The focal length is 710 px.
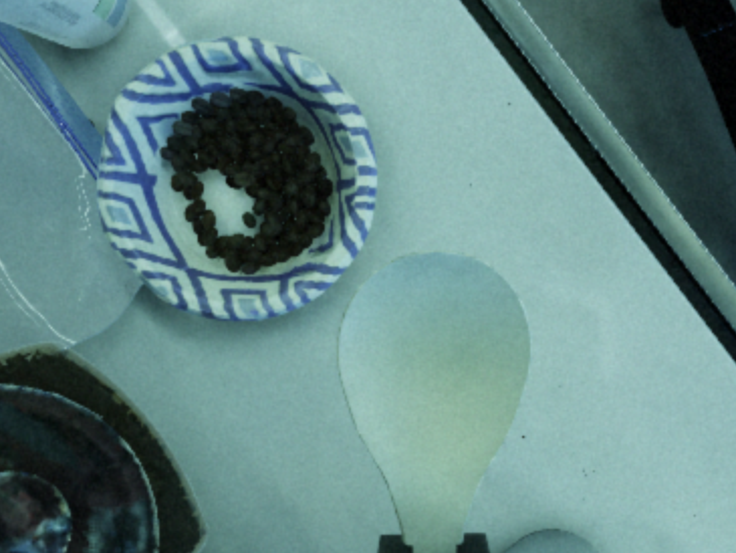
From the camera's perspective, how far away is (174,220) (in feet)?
1.39

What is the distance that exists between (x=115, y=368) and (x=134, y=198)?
10.4 cm

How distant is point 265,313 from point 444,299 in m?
0.26

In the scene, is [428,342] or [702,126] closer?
[428,342]

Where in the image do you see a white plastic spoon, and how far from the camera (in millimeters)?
(428, 362), 141 millimeters

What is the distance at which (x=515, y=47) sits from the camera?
46.8 cm

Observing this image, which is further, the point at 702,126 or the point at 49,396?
the point at 702,126

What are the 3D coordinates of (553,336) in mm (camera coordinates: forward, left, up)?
(412, -109, -35)

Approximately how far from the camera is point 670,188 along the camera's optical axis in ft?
4.04

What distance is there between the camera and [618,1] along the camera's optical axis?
123.0 centimetres

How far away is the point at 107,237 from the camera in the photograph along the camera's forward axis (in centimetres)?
39.4

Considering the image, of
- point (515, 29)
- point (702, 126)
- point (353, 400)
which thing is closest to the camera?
point (353, 400)

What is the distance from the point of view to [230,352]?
428mm

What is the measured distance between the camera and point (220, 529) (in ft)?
1.42

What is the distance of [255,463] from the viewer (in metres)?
0.43

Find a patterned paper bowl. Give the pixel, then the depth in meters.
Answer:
(154, 249), 0.403 meters

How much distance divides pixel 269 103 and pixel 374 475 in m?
0.23

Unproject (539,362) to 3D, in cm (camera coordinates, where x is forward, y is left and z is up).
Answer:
(41.3, -10.1, -5.1)

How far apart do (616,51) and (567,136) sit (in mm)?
877
